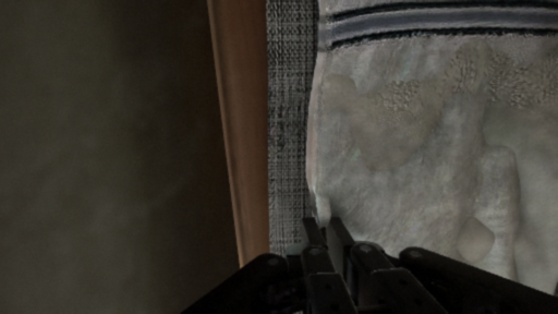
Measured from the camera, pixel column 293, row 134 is 17.5 centimetres away.
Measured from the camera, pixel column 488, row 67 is 16.0 centimetres away.
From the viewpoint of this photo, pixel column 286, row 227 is 18.7 centimetres away.
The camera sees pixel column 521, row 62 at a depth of 16.0 centimetres.
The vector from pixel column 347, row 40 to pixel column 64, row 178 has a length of 16.4 centimetres.
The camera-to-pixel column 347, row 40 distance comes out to 15.7 centimetres.
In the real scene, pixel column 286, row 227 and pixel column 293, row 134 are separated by 5.9 centimetres, point to point.
